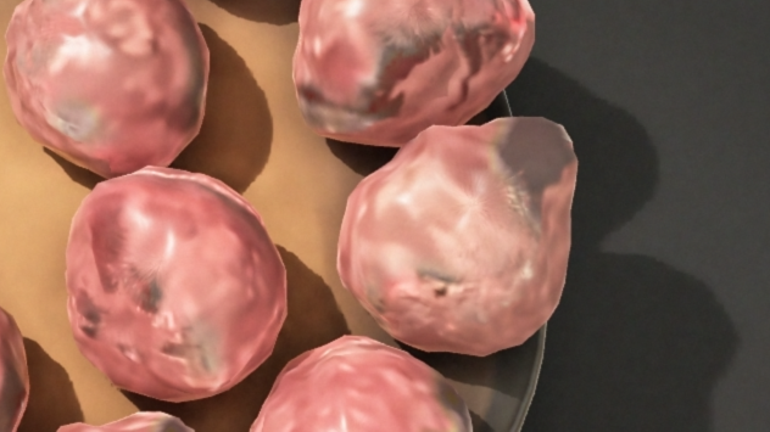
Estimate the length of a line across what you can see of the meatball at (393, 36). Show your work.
Actual size ≈ 7.0 cm
Opposite edges: (299, 22), (528, 56)
Size in the image = √((528 - 299)² + (56 - 22)²) = 232 px
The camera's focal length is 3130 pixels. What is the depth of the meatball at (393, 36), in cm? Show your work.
Distance = focal length × actual size / size in the image = 3130 × 7.0 / 232 = 94.4 cm
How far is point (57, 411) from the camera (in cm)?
91.3
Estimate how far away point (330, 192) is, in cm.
93.3
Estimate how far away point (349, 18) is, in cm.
89.3
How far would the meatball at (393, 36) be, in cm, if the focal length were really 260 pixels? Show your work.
Distance = focal length × actual size / size in the image = 260 × 7.0 / 232 = 7.8 cm
